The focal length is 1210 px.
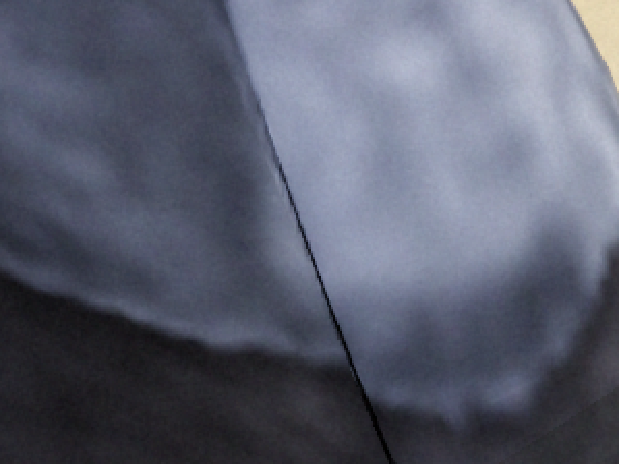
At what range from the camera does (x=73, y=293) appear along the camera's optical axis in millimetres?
103

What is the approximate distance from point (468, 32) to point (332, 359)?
0.031 metres

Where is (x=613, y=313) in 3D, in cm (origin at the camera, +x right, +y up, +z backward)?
(2.5, -0.7, -9.8)

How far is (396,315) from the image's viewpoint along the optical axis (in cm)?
10.7

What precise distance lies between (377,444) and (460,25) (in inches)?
1.48

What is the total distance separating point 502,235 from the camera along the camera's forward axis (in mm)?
101

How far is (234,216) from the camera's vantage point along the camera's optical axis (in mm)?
111

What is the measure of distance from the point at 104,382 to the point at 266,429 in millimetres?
15

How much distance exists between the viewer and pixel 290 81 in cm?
11.4

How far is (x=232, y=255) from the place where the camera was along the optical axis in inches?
4.30

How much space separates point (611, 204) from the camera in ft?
0.321

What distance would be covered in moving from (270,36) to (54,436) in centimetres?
4.4

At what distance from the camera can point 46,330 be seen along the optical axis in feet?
0.325

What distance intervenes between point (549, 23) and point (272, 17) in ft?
0.093

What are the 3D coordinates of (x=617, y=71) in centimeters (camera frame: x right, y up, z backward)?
(10.1, 5.3, -39.2)

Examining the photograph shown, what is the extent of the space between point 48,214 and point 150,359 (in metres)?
0.016

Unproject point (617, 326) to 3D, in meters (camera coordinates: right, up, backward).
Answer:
(0.025, -0.008, -0.099)

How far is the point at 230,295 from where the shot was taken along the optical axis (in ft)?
0.354
